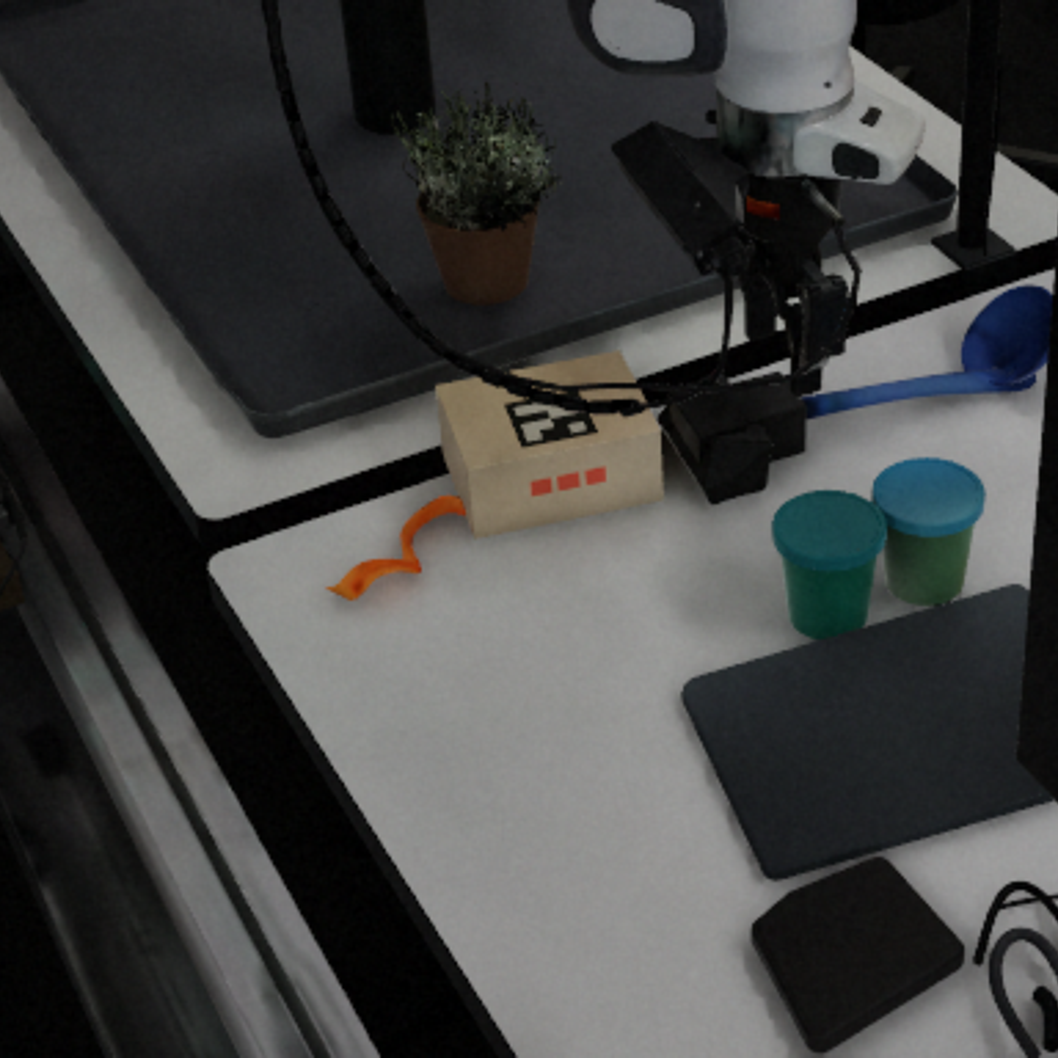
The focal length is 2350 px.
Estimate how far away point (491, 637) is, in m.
1.53
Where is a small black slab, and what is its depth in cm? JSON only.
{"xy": [888, 935], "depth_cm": 129.6}
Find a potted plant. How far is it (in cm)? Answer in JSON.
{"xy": [497, 227], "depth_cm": 176.9}
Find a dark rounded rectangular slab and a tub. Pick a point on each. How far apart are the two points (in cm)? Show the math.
Dark rounded rectangular slab: pixel (764, 725), depth ≈ 144.3 cm
Tub: pixel (907, 557), depth ≈ 151.3 cm
Gap across the image ≈ 13.9 cm
Depth gap = 151.3 - 144.3 = 7.0 cm
Straight-line distance = sqrt(gap across the image^2 + depth gap^2) = sqrt(13.9^2 + 7.0^2) = 15.6 cm
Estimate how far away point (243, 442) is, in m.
1.70
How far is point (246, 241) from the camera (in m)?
1.91
